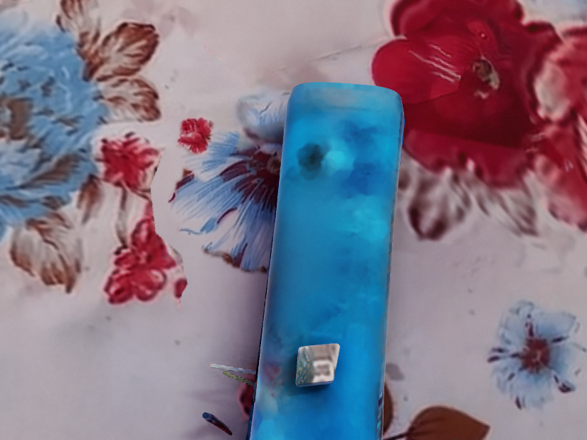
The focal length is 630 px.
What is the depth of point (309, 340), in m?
0.17
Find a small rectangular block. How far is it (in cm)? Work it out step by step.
Location: (319, 364)
Edges: (315, 385), (319, 344)
Span in pixels = sqrt((319 - 315)^2 + (385 - 344)^2) = 41 px
Physical span ≈ 1.1 cm
Distance = focal length * physical span / span in pixels = 630 * 1.1 / 41 = 16.9 cm
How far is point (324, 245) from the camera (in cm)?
18.2
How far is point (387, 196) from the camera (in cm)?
18.9
